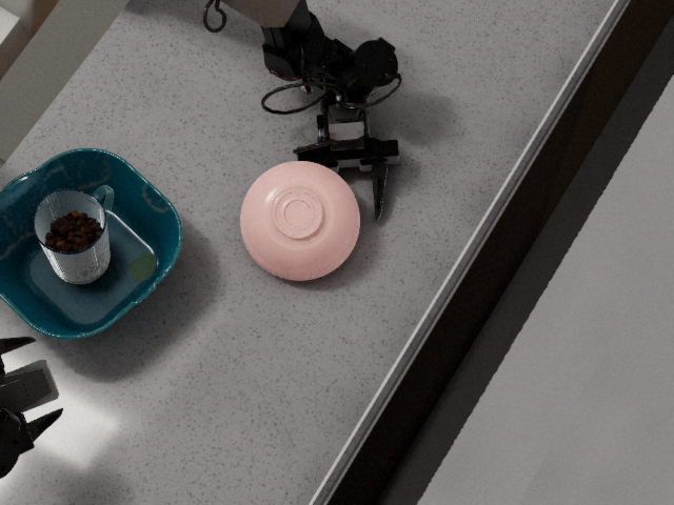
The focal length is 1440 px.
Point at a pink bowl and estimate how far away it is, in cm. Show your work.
Pixel: (310, 199)
Edge pixels: (240, 220), (359, 220)
Span in the image = 359 - 240 = 119 px
Actual span ≈ 14.4 cm
Depth = focal length * actual span / span in the image = 1440 * 14.4 / 119 = 174.3 cm
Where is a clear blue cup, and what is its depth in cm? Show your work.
Pixel: (71, 200)
Edge pixels: (35, 234), (108, 234)
Span in the image = 108 - 35 = 73 px
Actual span ≈ 8.4 cm
Depth = focal length * actual span / span in the image = 1440 * 8.4 / 73 = 165.7 cm
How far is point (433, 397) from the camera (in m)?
2.450
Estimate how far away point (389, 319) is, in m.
1.739
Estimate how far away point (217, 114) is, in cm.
184.4
